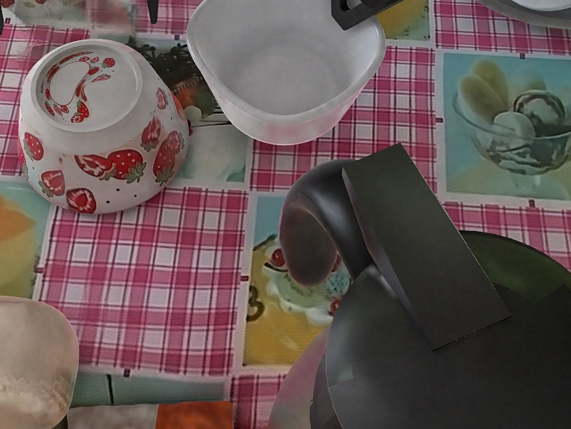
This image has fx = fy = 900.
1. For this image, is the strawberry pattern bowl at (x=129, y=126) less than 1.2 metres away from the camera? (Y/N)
Y
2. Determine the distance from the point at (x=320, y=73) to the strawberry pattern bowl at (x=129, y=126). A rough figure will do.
about 0.14 metres
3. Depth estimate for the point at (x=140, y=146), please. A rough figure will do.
about 0.56 metres
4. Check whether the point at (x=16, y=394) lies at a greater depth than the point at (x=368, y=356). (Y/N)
Y
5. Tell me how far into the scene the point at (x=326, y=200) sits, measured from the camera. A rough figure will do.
about 0.31 metres
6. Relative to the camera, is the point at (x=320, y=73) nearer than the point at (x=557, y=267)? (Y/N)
N
